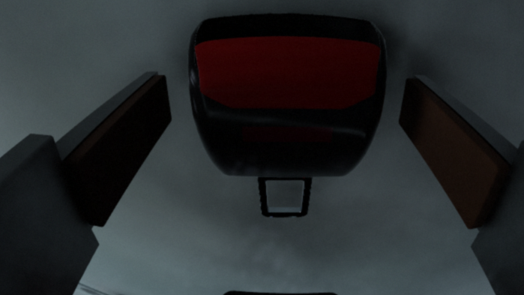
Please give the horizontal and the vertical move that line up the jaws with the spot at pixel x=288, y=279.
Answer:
Right: 7 millimeters, down: 194 millimeters
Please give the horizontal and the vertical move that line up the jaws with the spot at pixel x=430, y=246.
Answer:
Right: 114 millimeters, down: 142 millimeters
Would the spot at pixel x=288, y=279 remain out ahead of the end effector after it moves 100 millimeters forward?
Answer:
No
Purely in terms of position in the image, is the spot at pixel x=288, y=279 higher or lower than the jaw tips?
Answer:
Lower
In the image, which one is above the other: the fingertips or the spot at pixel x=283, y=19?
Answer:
The spot at pixel x=283, y=19
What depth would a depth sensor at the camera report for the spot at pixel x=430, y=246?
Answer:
189 millimeters
